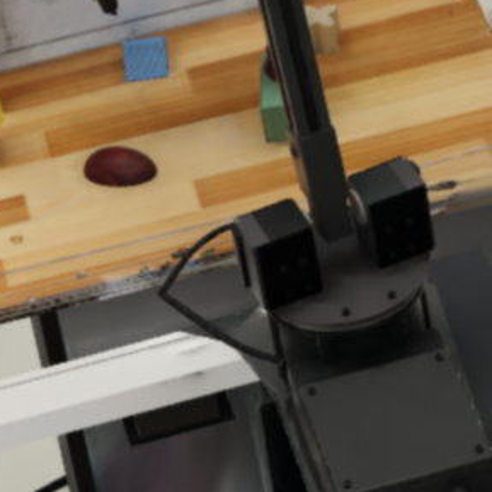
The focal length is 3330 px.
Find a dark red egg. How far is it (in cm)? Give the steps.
Position in the image: (120, 165)
Edge pixels: (83, 166), (156, 166)
Apparent size = 156 - 83 = 73 px
Physical size: about 4.8 cm
Distance = focal length * physical size / apparent size = 3330 * 4.8 / 73 = 219.0 cm
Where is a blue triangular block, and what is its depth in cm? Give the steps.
Position in the image: (142, 53)
Edge pixels: (124, 61), (168, 56)
Apparent size = sqrt((168 - 124)^2 + (61 - 56)^2) = 44 px
Physical size: about 3.0 cm
Distance = focal length * physical size / apparent size = 3330 * 3.0 / 44 = 227.0 cm
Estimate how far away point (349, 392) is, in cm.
186.5
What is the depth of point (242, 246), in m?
1.874
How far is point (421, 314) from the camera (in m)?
1.913
